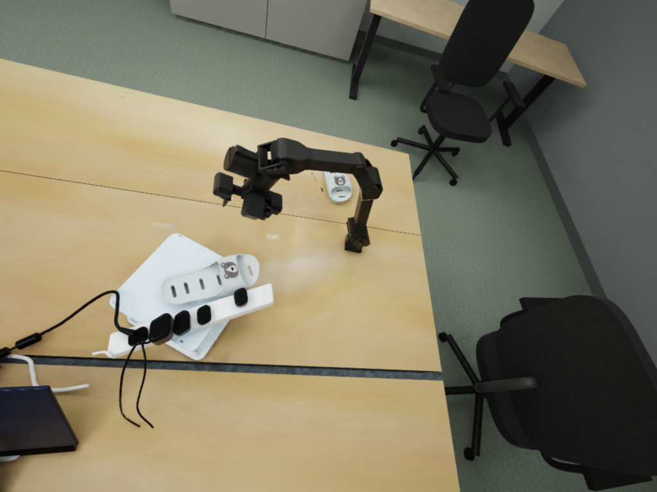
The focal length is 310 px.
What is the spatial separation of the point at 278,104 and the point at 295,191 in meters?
1.614

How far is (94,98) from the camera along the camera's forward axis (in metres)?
1.188

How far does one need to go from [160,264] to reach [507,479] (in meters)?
1.963

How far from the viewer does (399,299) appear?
110.5cm

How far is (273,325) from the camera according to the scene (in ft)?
3.127

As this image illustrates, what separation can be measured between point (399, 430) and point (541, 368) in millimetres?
557

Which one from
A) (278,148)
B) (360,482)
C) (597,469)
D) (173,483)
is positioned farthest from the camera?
(597,469)

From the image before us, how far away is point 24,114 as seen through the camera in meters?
1.082

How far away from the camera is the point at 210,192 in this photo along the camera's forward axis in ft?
3.671

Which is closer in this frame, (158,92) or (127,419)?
(127,419)

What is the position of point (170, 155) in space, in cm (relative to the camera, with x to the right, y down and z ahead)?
(-59.6, -34.2, 115.2)

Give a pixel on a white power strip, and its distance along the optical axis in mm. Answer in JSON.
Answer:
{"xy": [261, 295], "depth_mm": 797}

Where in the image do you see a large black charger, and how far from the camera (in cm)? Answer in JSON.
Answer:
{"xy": [160, 327], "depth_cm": 65.6}

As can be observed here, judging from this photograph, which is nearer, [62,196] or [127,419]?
[127,419]

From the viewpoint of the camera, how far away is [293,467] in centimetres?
79.6

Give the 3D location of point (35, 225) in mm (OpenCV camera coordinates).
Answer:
(-880, -63, 918)

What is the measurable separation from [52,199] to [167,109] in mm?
548

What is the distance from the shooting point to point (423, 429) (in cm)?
91.8

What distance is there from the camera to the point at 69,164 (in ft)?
3.397
